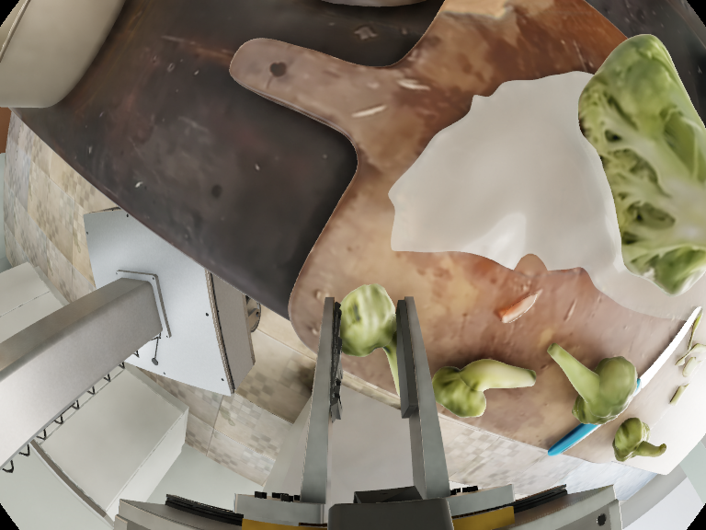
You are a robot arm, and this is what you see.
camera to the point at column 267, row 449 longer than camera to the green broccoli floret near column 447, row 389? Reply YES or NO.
YES.

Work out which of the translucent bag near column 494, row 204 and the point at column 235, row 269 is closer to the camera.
The translucent bag near column 494, row 204, by the look of it.

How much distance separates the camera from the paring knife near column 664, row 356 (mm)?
Roughly 132 mm from the viewpoint.

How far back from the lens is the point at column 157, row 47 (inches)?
Depth: 5.8 in.

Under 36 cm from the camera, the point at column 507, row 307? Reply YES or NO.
YES.

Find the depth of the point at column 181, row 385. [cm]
I'd estimate 134.4 cm.

